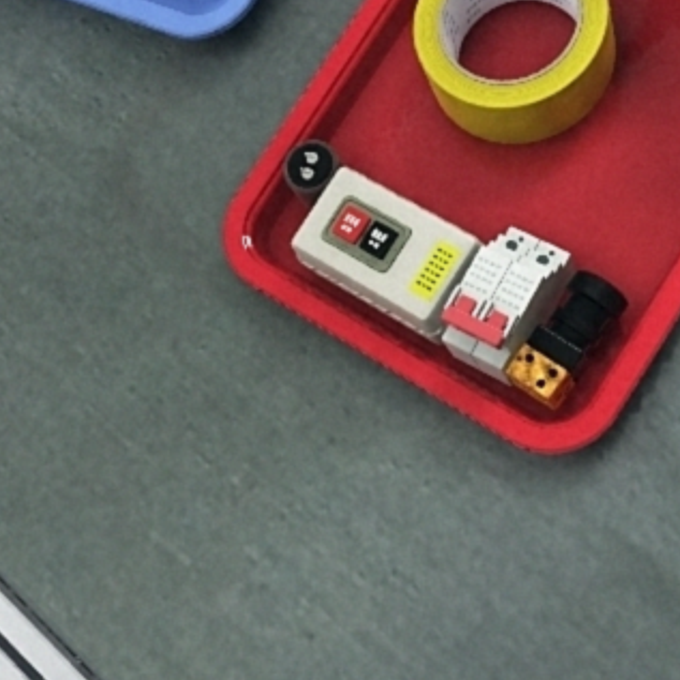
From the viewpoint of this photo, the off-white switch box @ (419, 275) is 72 centimetres away.
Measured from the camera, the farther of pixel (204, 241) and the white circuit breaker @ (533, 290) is pixel (204, 241).
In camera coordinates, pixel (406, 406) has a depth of 76 centimetres.
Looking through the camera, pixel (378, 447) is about 76 centimetres away.
